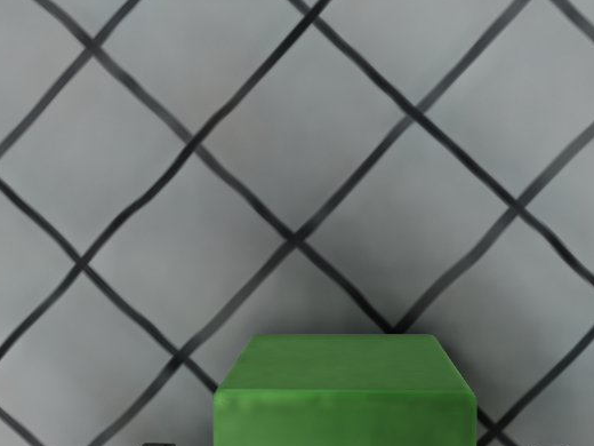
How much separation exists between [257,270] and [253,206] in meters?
0.018

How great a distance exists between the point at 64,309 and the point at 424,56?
122 millimetres

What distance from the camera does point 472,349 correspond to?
0.160 metres

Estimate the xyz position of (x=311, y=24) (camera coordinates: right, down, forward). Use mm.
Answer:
(4, -54, 159)

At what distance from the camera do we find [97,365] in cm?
16.7

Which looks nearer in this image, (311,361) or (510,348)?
(311,361)

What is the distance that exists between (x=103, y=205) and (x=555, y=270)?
12.6 centimetres

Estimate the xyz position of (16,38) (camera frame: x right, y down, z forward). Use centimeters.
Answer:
(-7.8, -5.1, 16.5)

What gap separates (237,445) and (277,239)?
63 millimetres

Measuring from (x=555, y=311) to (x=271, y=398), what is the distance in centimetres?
8.9

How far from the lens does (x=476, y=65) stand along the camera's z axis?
0.156 m

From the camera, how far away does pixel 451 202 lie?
0.520 ft

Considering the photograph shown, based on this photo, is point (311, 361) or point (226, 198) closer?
point (311, 361)

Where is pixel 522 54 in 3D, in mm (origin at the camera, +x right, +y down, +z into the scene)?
(60, -45, 155)

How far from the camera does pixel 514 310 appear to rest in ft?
0.519

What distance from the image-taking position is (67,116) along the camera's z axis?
16.5 centimetres

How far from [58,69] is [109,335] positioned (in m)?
0.075

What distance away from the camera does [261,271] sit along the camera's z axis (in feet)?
0.535

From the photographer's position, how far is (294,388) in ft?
0.371

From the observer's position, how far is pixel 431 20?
15.7 cm
